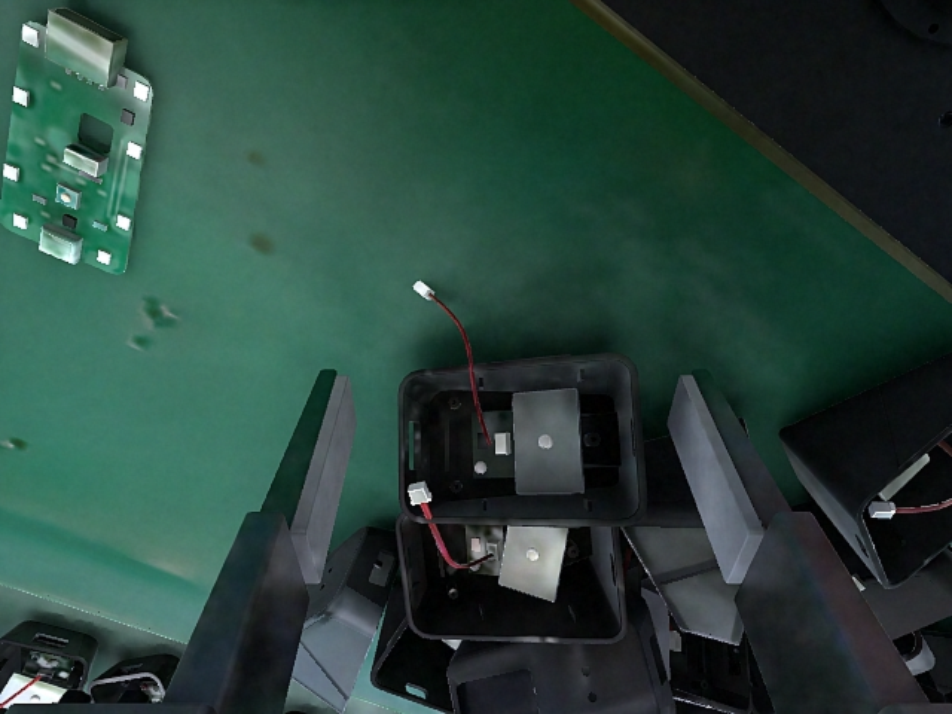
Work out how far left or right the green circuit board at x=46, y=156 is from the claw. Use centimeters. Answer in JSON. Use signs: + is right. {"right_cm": -11.3}
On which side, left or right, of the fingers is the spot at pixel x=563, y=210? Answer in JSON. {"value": "right"}
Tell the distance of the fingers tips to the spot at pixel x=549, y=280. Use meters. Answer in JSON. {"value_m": 0.034}
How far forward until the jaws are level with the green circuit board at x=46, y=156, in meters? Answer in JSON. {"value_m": 0.025}
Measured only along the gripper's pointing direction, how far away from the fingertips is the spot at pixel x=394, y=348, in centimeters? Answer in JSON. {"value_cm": 2.3}
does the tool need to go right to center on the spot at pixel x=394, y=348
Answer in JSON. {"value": false}
